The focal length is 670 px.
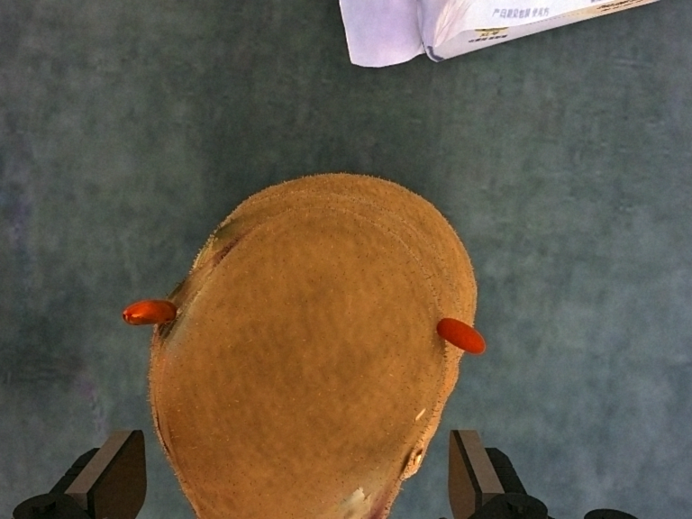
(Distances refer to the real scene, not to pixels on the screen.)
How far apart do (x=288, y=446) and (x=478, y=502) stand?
50 mm

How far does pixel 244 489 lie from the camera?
6.99 inches

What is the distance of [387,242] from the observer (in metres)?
0.20

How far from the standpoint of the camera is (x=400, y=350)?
181 millimetres

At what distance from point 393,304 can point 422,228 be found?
12.7cm

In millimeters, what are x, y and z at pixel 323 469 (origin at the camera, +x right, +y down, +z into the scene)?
(-6, 55, 176)

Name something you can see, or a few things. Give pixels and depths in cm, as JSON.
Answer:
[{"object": "brown capybara plush", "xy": [309, 370], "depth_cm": 16.9}]

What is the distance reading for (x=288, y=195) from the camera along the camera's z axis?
0.27 metres

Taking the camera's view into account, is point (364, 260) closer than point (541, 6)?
Yes

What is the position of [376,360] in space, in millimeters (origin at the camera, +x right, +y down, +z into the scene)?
(8, 27, 175)

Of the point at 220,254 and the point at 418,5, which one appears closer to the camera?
the point at 220,254

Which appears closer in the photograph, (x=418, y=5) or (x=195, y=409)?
(x=195, y=409)

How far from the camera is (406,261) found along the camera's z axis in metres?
0.20

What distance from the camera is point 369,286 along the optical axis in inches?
7.12

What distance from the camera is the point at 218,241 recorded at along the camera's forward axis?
0.817 ft

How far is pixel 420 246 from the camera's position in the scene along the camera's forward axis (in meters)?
0.26

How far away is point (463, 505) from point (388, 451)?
32 mm

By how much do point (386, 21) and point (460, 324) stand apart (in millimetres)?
190
